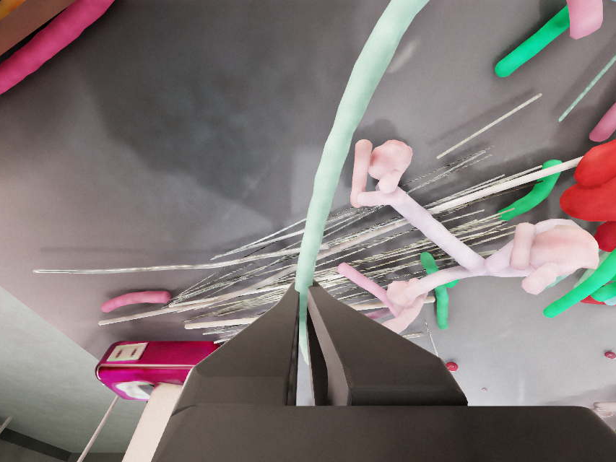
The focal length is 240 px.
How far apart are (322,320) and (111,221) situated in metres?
0.151

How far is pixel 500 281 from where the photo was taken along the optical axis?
6.98 inches

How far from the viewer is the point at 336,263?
16.5 centimetres

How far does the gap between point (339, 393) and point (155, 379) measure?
0.718 feet

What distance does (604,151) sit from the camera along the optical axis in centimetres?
10.5

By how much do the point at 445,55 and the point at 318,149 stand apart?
6.0 centimetres

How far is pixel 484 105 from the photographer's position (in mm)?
111

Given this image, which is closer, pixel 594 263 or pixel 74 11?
pixel 74 11

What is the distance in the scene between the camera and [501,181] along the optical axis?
12.7 centimetres

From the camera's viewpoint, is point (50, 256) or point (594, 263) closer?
point (594, 263)

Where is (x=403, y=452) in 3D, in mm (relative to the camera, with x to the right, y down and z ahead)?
(13, 32, 36)

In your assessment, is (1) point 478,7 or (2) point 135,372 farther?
(2) point 135,372

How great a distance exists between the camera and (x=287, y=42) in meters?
0.095

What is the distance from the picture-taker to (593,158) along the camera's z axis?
107mm

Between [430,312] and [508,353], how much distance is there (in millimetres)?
105

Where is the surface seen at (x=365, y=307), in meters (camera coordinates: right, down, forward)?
(0.040, 0.056, 0.179)

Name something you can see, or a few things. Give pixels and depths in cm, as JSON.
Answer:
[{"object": "long pink pipe cleaner", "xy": [28, 53], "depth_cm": 8.8}, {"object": "green bent rod", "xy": [441, 298], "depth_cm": 17.3}, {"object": "long light green pipe cleaner", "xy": [386, 38], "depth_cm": 5.9}, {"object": "pink curved rod", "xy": [156, 297], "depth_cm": 17.6}]

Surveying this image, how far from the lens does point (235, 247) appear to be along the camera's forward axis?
157 millimetres
